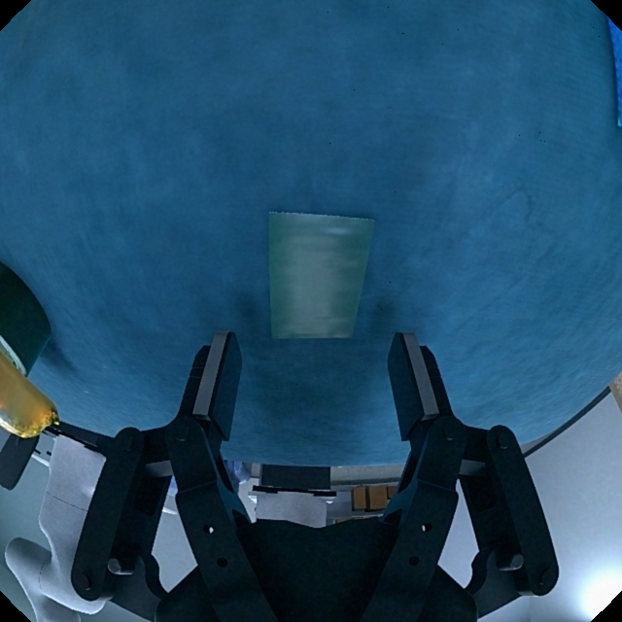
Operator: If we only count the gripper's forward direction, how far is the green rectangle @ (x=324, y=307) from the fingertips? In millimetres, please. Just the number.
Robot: 40
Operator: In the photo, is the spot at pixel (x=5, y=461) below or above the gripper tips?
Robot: below
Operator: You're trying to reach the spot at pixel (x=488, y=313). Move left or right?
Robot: right
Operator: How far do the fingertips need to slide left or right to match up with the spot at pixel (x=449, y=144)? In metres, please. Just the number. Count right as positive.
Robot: 0.053
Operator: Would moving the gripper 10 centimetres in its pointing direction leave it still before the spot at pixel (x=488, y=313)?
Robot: no
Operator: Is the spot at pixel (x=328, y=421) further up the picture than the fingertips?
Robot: no
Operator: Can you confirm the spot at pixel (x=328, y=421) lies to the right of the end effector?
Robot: yes
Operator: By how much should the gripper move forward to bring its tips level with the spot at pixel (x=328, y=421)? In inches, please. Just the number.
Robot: 1.7
